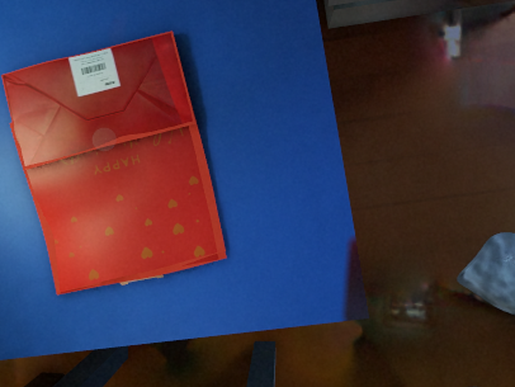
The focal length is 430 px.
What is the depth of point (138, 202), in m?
0.440
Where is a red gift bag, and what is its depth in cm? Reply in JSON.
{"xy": [75, 188], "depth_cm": 44.0}
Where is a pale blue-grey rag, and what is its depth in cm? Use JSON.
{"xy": [501, 277], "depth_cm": 84.2}
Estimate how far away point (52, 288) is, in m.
0.448
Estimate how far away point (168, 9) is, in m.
0.449
